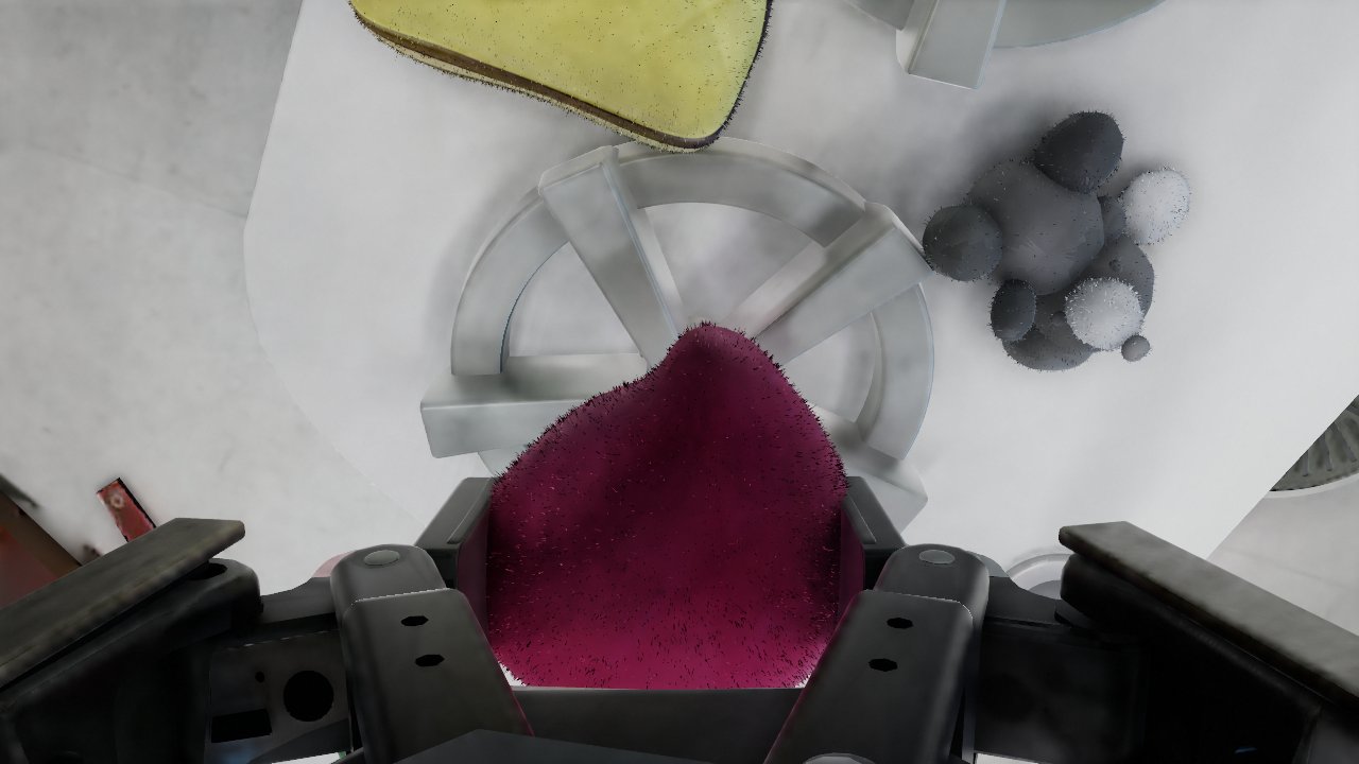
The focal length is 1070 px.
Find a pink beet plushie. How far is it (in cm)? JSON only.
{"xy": [653, 577], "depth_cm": 13.9}
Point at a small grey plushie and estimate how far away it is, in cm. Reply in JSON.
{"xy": [1063, 282], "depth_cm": 25.5}
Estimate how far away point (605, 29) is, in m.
0.202
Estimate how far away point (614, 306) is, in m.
0.264
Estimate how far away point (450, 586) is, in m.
0.134
